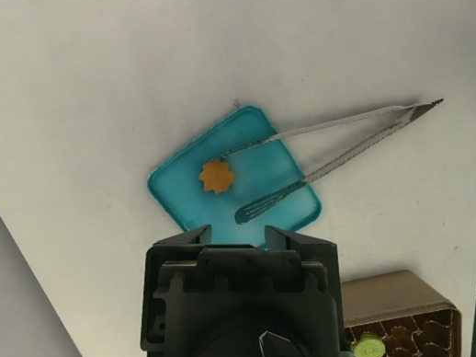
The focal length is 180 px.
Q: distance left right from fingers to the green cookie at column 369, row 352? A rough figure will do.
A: 19 cm right.
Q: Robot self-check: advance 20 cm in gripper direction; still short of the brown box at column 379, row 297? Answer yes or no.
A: No.
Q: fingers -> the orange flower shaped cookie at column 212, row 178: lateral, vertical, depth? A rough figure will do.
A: 3 cm left / 7 cm up / 5 cm forward.
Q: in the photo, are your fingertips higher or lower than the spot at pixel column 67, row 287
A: Higher.
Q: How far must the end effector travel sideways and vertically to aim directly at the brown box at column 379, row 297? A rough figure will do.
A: 21 cm right / 10 cm down.
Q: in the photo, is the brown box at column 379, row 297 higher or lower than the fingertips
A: Lower.
